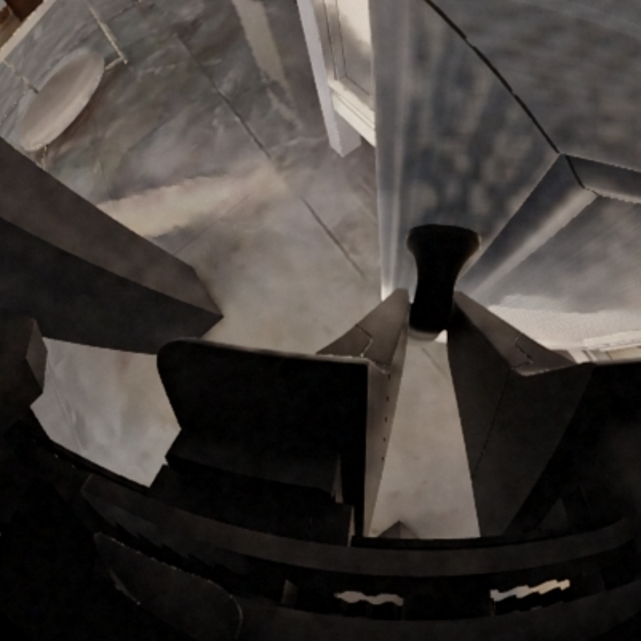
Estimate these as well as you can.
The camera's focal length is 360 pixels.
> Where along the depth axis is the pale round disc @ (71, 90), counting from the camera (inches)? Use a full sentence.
The estimated depth of the pale round disc @ (71, 90) from the camera is 35.1 in.
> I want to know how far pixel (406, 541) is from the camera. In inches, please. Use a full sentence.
In this image, the depth of pixel (406, 541) is roughly 1.7 in.
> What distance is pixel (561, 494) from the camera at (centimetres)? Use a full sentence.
The depth of pixel (561, 494) is 4.3 cm.
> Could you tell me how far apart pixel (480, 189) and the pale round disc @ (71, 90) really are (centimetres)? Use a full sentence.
Going straight from pixel (480, 189) to the pale round disc @ (71, 90) covers 147.7 cm.
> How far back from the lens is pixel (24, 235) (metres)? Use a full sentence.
The estimated depth of pixel (24, 235) from the camera is 0.257 m.
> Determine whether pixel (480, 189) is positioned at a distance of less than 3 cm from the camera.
No
